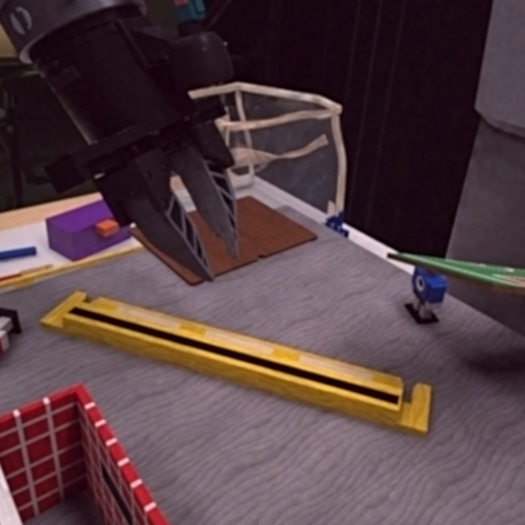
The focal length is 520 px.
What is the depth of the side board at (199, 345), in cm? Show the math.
Physical size ≈ 27.5 cm
Edges: (58, 305), (428, 412)
Size in the image = sqrt((428 - 58)^2 + (412 - 305)^2) = 385 px
Depth = focal length * physical size / size in the image = 520 * 27.5 / 385 = 37.1 cm
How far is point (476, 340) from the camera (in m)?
0.416
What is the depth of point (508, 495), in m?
0.294
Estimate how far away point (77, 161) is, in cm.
25.6
